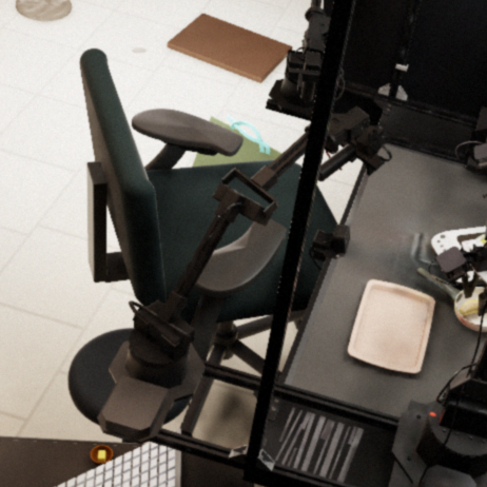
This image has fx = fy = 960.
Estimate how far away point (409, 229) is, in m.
2.123
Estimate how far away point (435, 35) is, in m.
2.347
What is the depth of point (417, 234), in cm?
211.5
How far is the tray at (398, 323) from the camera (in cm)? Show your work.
Physical size ≈ 14.6 cm
Opposite edges: (356, 317), (428, 335)
Size in the image = √((428 - 356)² + (335 - 317)²) = 74 px
Distance from the camera = focal length · physical size / size in the image = 960 · 14.6 / 74 = 189.4 cm
